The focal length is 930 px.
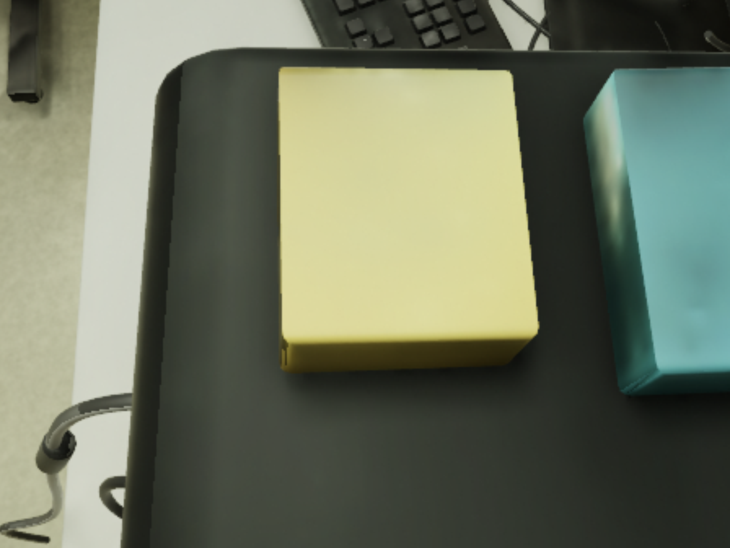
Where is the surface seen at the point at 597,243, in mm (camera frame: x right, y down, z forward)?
(69, -9, 275)

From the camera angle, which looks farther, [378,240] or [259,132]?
[259,132]

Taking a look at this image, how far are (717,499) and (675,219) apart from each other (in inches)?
3.03

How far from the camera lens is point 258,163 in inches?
11.09

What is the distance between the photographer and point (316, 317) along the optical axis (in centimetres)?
23.3

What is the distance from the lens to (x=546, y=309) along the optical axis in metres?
0.268

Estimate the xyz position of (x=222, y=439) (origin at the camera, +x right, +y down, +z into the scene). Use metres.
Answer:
(-0.039, 0.045, 0.253)

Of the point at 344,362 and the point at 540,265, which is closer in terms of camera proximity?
the point at 344,362

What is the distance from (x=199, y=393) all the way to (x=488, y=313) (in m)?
0.084

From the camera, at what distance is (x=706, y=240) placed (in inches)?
9.70

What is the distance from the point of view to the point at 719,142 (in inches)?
10.10

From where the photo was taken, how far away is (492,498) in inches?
9.80

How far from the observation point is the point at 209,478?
0.250 metres

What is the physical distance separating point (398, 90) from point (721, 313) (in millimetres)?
105

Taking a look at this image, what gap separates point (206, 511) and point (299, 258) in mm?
72

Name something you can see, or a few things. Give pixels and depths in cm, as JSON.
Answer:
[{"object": "yellow box", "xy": [430, 199], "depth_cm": 24.6}]

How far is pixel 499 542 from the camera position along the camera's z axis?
0.245 meters

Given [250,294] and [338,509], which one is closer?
[338,509]
